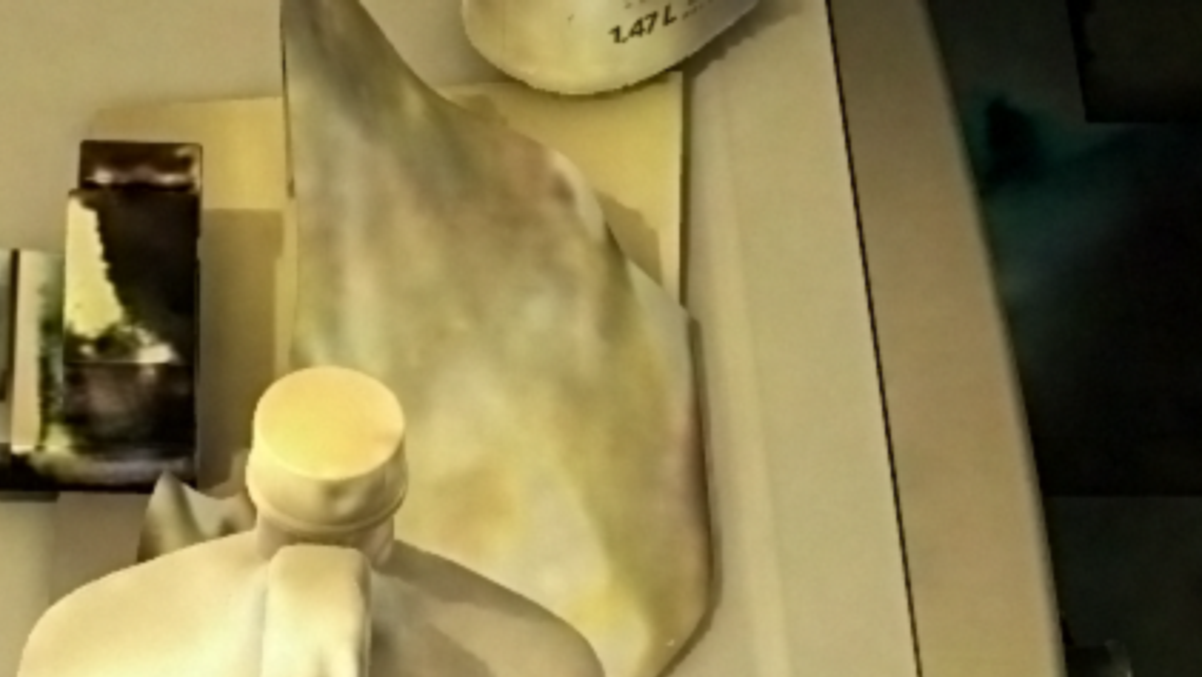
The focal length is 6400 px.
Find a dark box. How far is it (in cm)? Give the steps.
Pixel: (124, 307)
Opposite edges: (86, 491), (90, 140)
Size in the image = sqrt((90 - 86)**2 + (491 - 140)**2) = 351 px
Physical size ~ 11.3 cm
Depth = focal length * physical size / size in the image = 6400 * 11.3 / 351 = 206.0 cm
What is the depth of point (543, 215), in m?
2.01
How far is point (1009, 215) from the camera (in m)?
3.17
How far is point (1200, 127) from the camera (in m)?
3.21
